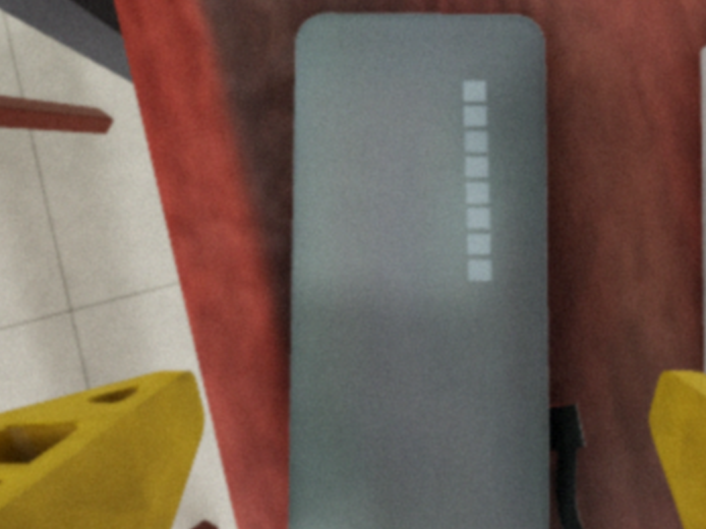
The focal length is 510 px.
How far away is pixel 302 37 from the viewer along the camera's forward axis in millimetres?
138

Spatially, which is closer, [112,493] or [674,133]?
[112,493]

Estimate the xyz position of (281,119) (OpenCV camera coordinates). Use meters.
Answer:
(-0.021, -0.047, 0.163)

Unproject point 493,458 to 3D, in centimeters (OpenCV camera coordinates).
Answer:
(3.8, 5.1, 13.5)

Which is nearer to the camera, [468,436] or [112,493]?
[112,493]

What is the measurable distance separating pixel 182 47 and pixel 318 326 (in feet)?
0.332

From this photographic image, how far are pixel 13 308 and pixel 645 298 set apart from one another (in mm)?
1137

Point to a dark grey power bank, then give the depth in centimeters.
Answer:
(428,163), 13.4 centimeters

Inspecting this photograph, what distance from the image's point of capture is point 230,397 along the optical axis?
169 mm

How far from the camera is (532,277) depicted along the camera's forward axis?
0.431 feet

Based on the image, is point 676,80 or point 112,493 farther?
point 676,80

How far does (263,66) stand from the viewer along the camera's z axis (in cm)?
16.3

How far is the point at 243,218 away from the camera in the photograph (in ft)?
0.546

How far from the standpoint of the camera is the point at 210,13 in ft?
0.542

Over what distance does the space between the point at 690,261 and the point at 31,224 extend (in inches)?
44.23

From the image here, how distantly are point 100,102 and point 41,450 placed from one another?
1067mm

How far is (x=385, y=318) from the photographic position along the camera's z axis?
13.8cm

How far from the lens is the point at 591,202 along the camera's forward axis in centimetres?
15.0
